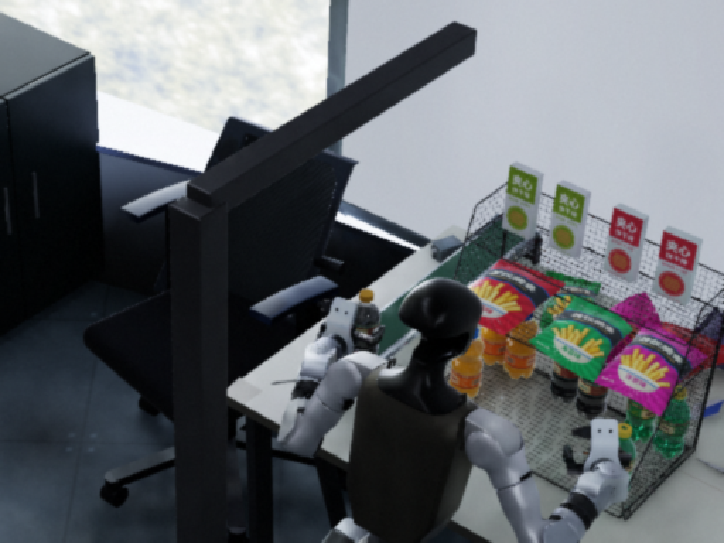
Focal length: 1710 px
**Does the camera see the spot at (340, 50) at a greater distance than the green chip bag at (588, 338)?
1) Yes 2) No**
1)

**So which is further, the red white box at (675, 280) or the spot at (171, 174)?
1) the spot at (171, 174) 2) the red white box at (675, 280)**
1)

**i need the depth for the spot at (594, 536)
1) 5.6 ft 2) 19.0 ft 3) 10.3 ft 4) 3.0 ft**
3)

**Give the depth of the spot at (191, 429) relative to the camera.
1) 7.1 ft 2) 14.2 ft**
1)

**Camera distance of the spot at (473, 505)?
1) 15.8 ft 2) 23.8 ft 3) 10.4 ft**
3)

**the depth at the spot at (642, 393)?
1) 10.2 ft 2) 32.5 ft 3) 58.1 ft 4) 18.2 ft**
1)

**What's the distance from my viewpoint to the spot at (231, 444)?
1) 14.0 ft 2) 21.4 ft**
1)

